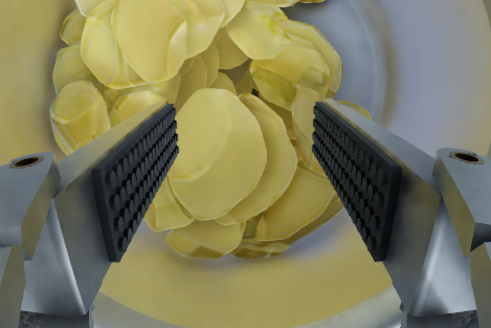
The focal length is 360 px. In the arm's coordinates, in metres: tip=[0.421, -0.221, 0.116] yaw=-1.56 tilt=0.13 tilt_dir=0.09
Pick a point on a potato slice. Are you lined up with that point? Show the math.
Potato slice: pixel (141, 14)
Going straight down, the gripper lands at: (245, 117)
Gap right in the image: about -0.052 m
Gap up in the image: about 0.059 m
Image right, in the arm's axes = (cos(yaw), sin(yaw)) = (cos(-1.56), sin(-1.56)) = (0.011, -1.000)
Image up, in the arm's axes = (-sin(yaw), cos(yaw)) = (1.000, 0.011)
Move = gap right * image right + gap up * image up = -0.052 * (0.011, -1.000) + 0.059 * (1.000, 0.011) = (0.058, 0.053) m
Target = tip + move = (0.421, -0.221) + (0.058, 0.053) = (0.479, -0.168) m
Distance to move = sqrt(0.058^2 + 0.053^2) = 0.079 m
Lined up (within 0.02 m)? 0.079 >= 0.02, so no
